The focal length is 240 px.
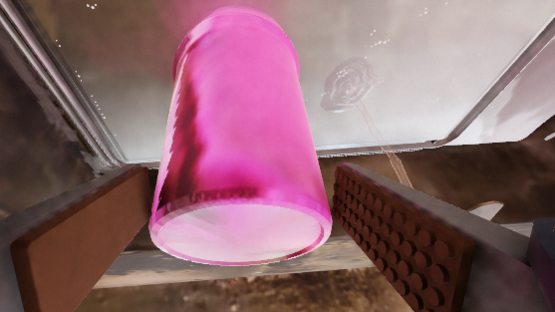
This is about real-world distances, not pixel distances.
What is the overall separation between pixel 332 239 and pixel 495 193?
22.1cm

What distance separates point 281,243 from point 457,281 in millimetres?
76

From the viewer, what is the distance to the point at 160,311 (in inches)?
12.99

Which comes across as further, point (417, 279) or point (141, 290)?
point (141, 290)

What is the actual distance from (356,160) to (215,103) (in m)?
0.296

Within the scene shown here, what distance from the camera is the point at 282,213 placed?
0.088 m

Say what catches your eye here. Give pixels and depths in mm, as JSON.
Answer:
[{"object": "pink cup", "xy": [232, 165], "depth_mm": 80}, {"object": "metal tray", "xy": [33, 63], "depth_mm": 181}]

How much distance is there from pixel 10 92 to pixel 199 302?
1.131 ft

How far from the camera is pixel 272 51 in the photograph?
5.36 inches

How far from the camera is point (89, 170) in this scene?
10.85 inches

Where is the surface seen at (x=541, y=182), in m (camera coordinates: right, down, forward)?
(0.331, 0.035, 0.376)

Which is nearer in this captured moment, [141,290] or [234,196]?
[234,196]

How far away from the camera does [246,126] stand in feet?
0.303

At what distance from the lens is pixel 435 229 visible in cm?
5.0

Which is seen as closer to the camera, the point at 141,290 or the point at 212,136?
the point at 212,136

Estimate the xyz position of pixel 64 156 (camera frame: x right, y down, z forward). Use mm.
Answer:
(-240, -1, 232)

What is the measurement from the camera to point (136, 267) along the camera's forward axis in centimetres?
28.3

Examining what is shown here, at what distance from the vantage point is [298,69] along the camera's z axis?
0.581 feet
